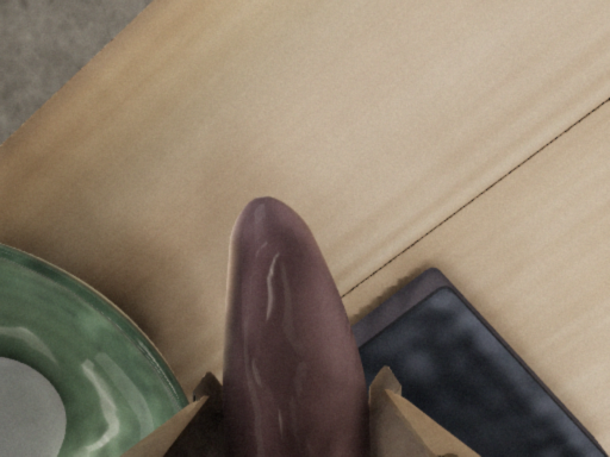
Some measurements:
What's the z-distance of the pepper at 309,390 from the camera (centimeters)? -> About 12.9 cm
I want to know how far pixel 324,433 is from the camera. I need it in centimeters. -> About 13.0 cm
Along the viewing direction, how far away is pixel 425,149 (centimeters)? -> About 23.3 cm
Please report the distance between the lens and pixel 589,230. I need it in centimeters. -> About 24.3 cm
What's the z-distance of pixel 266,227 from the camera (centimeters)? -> About 13.0 cm
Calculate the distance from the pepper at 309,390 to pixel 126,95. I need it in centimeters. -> About 15.2 cm
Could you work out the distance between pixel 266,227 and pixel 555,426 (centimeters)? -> About 18.3 cm
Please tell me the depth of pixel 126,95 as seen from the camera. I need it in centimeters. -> About 22.6 cm
